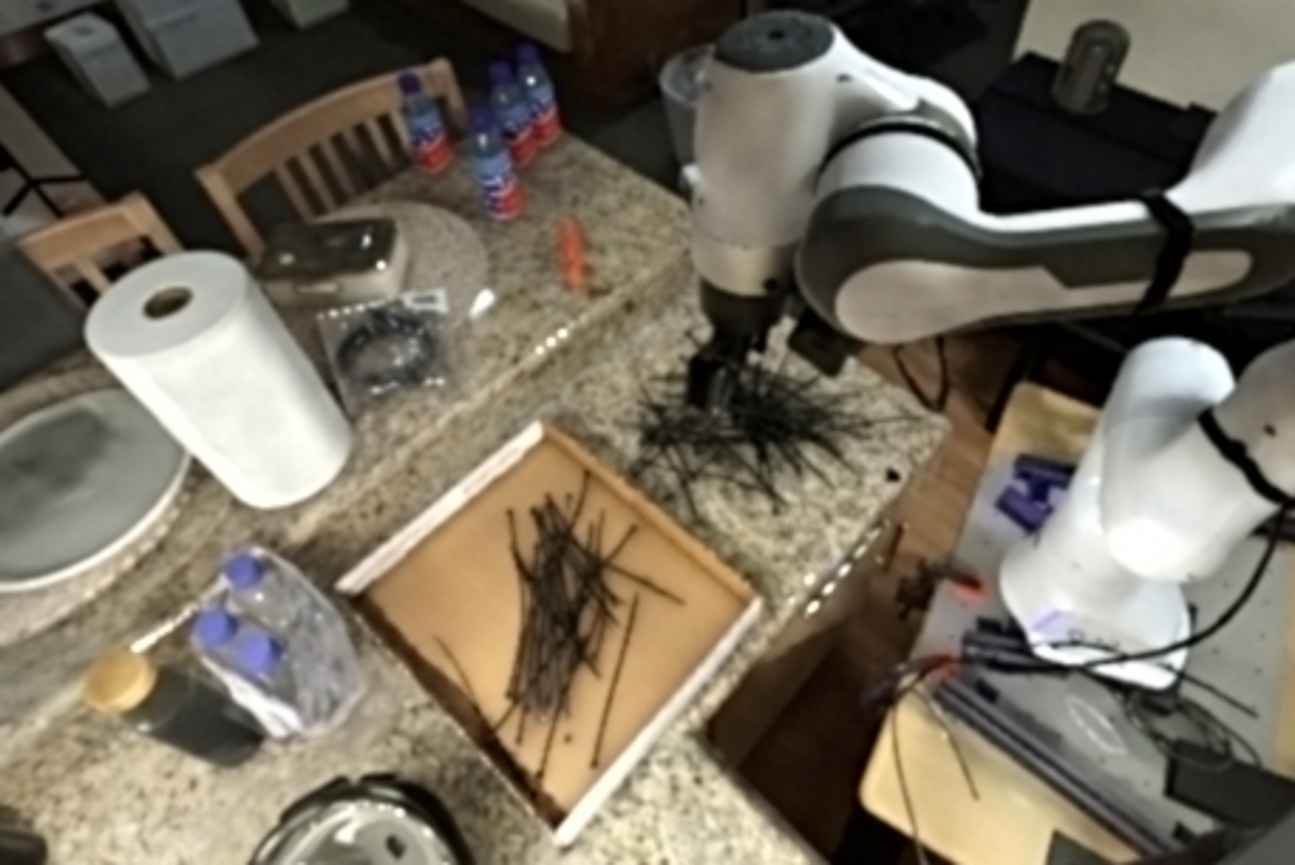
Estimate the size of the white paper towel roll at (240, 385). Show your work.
Actual span ≈ 30.7 cm
Opposite edges: (132, 272), (330, 479)
Apparent span = √((330 - 132)² + (479 - 272)²) = 286 px
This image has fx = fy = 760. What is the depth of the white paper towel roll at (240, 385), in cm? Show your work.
Depth = focal length · actual span / apparent span = 760 · 30.7 / 286 = 81.6 cm
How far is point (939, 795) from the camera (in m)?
0.892
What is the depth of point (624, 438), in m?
1.110
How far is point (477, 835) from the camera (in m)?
0.798
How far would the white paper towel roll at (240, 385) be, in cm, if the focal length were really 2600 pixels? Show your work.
Depth = focal length · actual span / apparent span = 2600 · 30.7 / 286 = 279.1 cm
